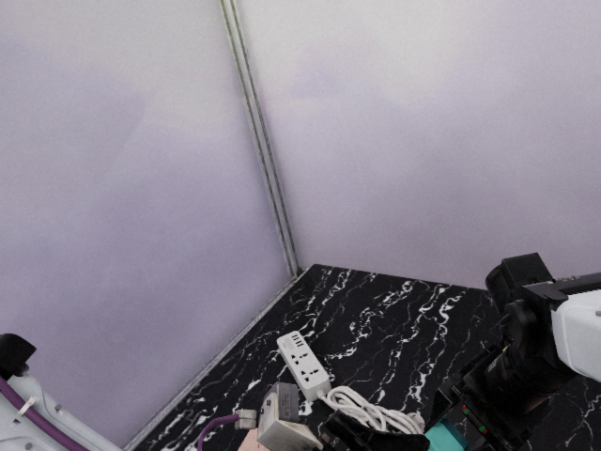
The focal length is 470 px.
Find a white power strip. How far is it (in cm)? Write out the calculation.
Position in the image: (300, 361)
Edges: (292, 373), (316, 359)
Size in pixels = √((316 - 292)² + (373 - 359)²) = 28 px
Actual size ≈ 5.2 cm
Depth = focal length · actual size / size in pixels = 470 · 5.2 / 28 = 87.3 cm
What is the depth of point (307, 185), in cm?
112.0
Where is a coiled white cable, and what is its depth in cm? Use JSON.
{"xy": [412, 427], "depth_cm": 67.7}
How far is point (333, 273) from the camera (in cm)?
115.7
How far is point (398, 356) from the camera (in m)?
0.861
